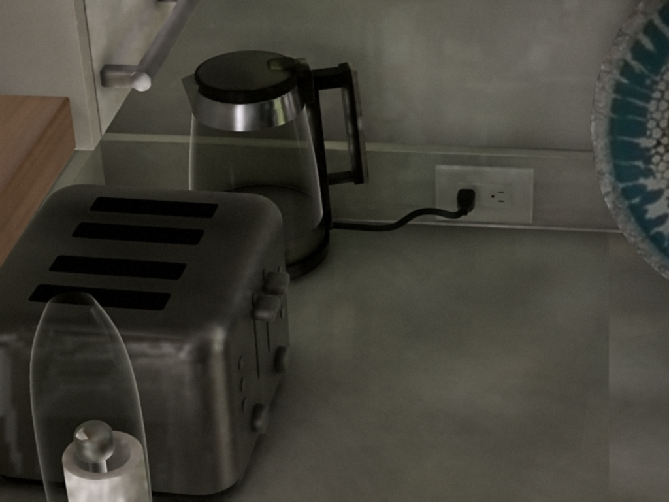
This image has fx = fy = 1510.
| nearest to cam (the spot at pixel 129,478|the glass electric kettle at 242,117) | the spot at pixel 129,478 |
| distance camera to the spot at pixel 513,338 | 1.71 m |
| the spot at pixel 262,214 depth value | 1.58 m |
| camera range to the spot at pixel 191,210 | 1.61 m |
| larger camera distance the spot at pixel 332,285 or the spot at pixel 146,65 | the spot at pixel 332,285 |
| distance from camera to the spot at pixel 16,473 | 1.50 m |
